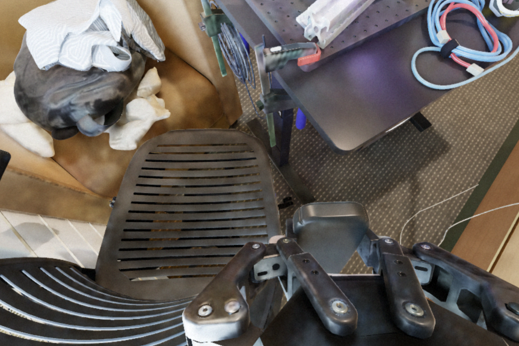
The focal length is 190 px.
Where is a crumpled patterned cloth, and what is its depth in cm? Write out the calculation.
Position in the image: (79, 37)
Edges: (36, 64), (146, 12)
Size in the image = √((146 − 36)² + (64 − 12)²) = 122 px
Physical size ≈ 33.2 cm
Distance from the camera = focal length × physical size / size in the image = 190 × 33.2 / 122 = 51.7 cm
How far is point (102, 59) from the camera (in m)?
0.503
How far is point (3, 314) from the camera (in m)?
0.242
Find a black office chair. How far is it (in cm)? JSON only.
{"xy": [155, 341], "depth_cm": 20.7}
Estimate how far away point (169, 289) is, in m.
0.510
